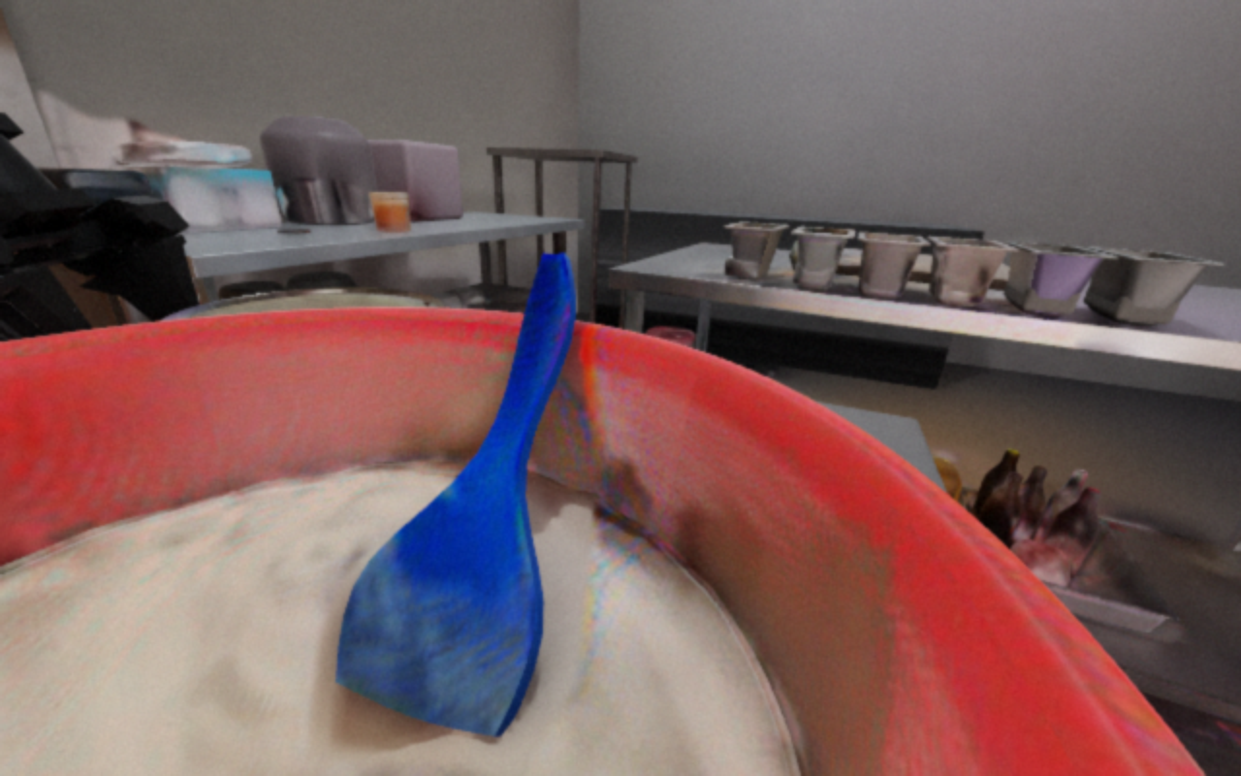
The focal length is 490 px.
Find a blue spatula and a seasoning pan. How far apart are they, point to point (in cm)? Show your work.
Blue spatula: pixel (441, 654), depth ≈ 14.4 cm
Seasoning pan: pixel (823, 258), depth ≈ 88.4 cm
Difference in the image plane ≈ 52.1 cm
Depth difference = 88.4 − 14.4 = 74.0 cm
Total distance = √(difference in the image plane² + depth difference²) = √(52.1² + 74.0²) = 90.5 cm
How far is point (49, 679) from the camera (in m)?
0.151
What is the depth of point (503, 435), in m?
0.187
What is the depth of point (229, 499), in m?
0.206
